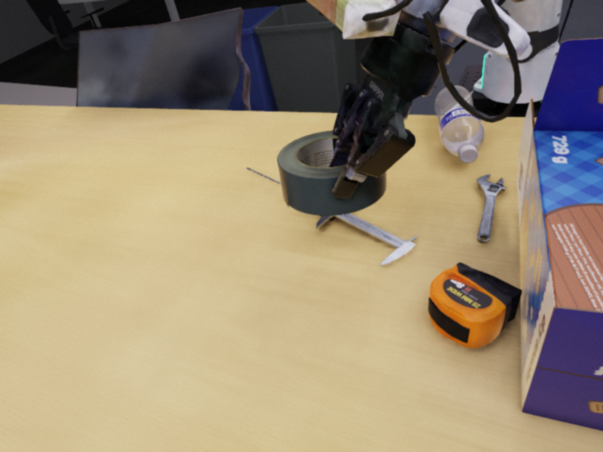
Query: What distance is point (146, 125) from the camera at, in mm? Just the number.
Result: 1102
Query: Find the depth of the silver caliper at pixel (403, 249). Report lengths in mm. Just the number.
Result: 622
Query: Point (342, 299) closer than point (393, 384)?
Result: Nope.
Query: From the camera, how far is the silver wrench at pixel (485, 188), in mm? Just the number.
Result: 683
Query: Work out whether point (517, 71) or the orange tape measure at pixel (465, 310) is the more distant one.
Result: orange tape measure at pixel (465, 310)
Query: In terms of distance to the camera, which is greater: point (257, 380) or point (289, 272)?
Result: point (289, 272)
